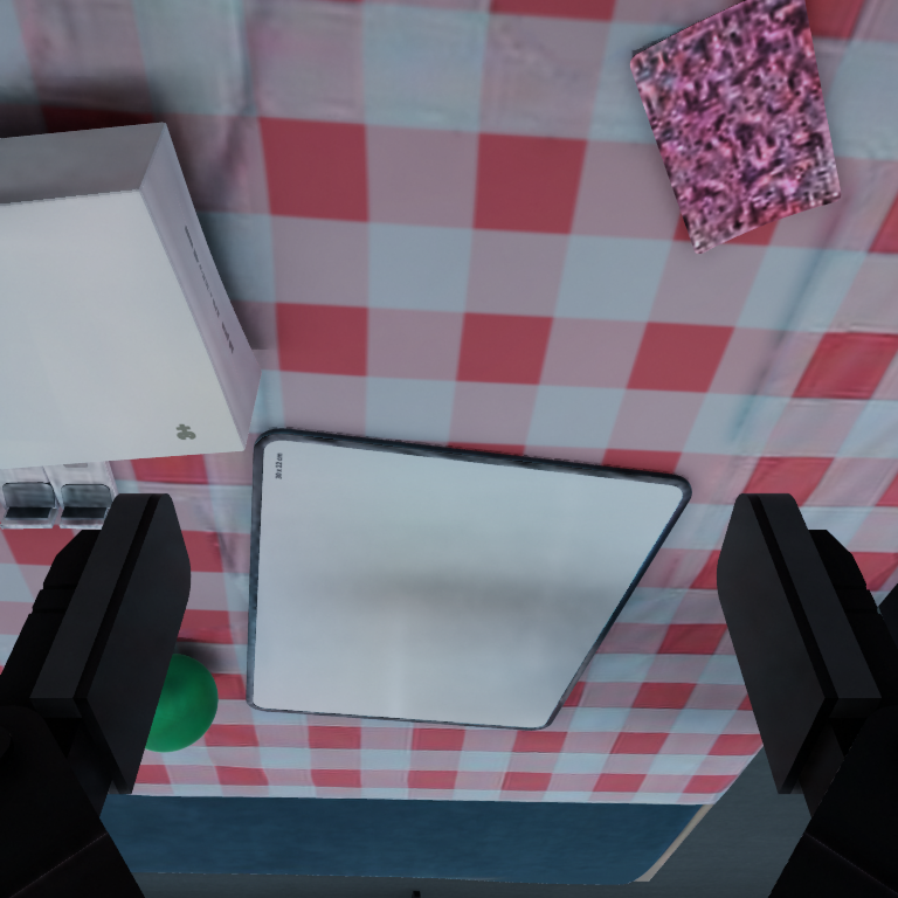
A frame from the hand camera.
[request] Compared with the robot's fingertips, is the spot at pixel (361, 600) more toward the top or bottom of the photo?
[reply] bottom
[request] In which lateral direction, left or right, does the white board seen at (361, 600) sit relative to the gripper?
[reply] left
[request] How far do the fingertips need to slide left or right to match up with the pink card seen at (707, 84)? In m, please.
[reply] 0.089 right
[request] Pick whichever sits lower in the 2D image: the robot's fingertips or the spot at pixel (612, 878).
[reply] the spot at pixel (612, 878)
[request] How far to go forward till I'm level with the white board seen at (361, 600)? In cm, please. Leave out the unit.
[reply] 24.7
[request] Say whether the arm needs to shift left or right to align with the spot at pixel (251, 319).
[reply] left
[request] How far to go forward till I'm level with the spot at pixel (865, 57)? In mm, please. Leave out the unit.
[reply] 211
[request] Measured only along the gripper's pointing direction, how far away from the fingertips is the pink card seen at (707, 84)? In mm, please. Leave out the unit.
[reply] 210
